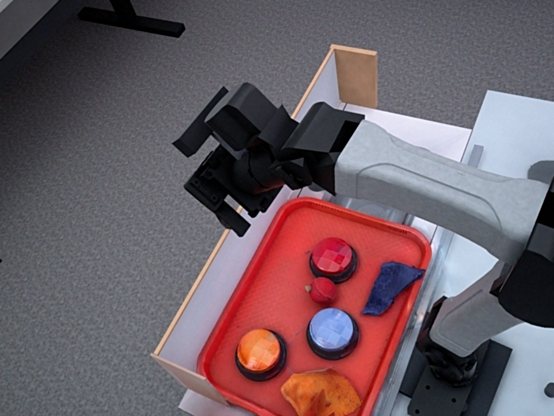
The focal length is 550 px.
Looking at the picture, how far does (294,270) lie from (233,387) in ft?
0.76

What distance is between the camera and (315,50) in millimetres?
2468

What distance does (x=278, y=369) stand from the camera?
0.89 metres

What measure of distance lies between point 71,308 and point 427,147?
1.39 metres

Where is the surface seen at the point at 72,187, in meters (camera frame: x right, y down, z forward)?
(-0.842, -0.086, 2.249)

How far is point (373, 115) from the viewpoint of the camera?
1191 mm

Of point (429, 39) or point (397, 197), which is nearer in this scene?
point (397, 197)

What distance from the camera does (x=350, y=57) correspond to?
1.11 metres

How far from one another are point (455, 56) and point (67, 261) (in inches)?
69.47

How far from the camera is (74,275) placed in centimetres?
199.5

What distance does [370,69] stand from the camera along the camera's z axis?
1.11m

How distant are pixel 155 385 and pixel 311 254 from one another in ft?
3.14

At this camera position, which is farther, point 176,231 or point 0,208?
point 0,208

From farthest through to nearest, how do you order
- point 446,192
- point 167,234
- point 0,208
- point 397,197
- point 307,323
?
point 0,208
point 167,234
point 307,323
point 397,197
point 446,192

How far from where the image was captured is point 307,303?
3.148 feet

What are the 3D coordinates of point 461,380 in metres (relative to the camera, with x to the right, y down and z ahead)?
(0.272, 0.253, 0.802)

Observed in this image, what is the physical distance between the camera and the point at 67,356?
181.4 cm
